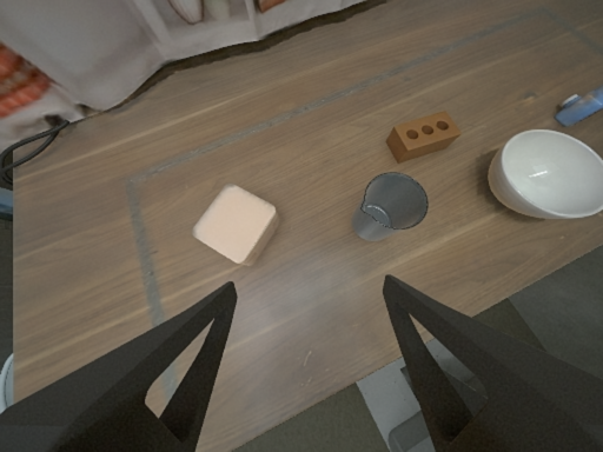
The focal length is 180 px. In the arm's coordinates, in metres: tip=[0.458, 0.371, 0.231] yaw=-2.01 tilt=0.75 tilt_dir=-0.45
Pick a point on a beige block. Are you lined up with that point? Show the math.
Beige block: pixel (234, 221)
Where the gripper would land if lowered straight down: (308, 281)
Gap right in the image ~ -0.105 m
Gap up in the image ~ 0.085 m
Image right, in the arm's axes = (cos(yaw), sin(yaw)) = (cos(-2.01), sin(-2.01)) = (-0.425, -0.905)
Image up, in the arm's axes = (-sin(yaw), cos(yaw)) = (0.905, -0.425)
Move = gap right * image right + gap up * image up = -0.105 * (-0.425, -0.905) + 0.085 * (0.905, -0.425) = (0.122, 0.059) m
Goal = tip + move = (0.458, 0.371) + (0.122, 0.059) = (0.580, 0.430) m
Distance to move = sqrt(0.122**2 + 0.059**2) = 0.136 m
Lined up (within 0.02 m)? 0.136 >= 0.02, so no
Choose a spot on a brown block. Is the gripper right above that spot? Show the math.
Brown block: pixel (412, 140)
Where the gripper would land if lowered straight down: (308, 281)
Gap right in the image ~ 0.184 m
Gap up in the image ~ 0.230 m
Image right, in the arm's axes = (cos(yaw), sin(yaw)) = (cos(-2.01), sin(-2.01)) = (-0.425, -0.905)
Image up, in the arm's axes = (-sin(yaw), cos(yaw)) = (0.905, -0.425)
Move = gap right * image right + gap up * image up = 0.184 * (-0.425, -0.905) + 0.230 * (0.905, -0.425) = (0.130, -0.264) m
Goal = tip + move = (0.458, 0.371) + (0.130, -0.264) = (0.588, 0.107) m
Distance to move = sqrt(0.130**2 + (-0.264)**2) = 0.294 m
Lined up (within 0.02 m)? 0.294 >= 0.02, so no
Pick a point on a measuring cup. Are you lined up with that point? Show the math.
Measuring cup: pixel (384, 204)
Where the gripper would land if lowered straight down: (308, 281)
Gap right in the image ~ 0.129 m
Gap up in the image ~ 0.123 m
Image right, in the arm's axes = (cos(yaw), sin(yaw)) = (cos(-2.01), sin(-2.01)) = (-0.425, -0.905)
Image up, in the arm's axes = (-sin(yaw), cos(yaw)) = (0.905, -0.425)
Move = gap right * image right + gap up * image up = 0.129 * (-0.425, -0.905) + 0.123 * (0.905, -0.425) = (0.056, -0.169) m
Goal = tip + move = (0.458, 0.371) + (0.056, -0.169) = (0.514, 0.202) m
Distance to move = sqrt(0.056**2 + (-0.169)**2) = 0.178 m
Lined up (within 0.02 m)? 0.178 >= 0.02, so no
